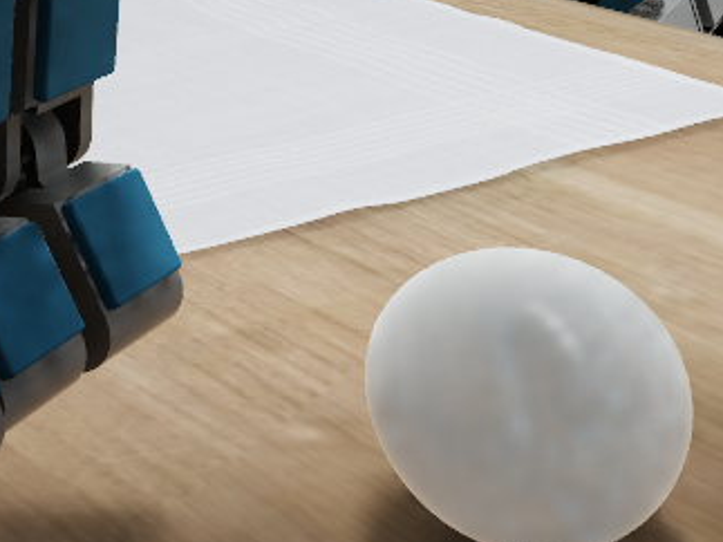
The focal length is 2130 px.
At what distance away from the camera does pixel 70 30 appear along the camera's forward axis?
1.084ft

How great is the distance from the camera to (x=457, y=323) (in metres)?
0.32

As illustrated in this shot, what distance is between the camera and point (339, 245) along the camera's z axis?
49.2 centimetres

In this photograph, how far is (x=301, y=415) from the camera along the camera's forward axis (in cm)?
40.1

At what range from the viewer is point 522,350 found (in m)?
0.32

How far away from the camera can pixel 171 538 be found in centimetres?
35.7

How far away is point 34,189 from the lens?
342 millimetres

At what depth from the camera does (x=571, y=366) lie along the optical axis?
31.3 centimetres

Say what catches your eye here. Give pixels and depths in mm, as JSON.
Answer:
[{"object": "white ball", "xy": [471, 397], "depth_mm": 316}]

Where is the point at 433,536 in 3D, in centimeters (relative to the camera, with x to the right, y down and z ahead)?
(1.2, 4.3, 34.9)

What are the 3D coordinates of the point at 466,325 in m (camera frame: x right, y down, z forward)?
(0.016, 0.008, 0.321)
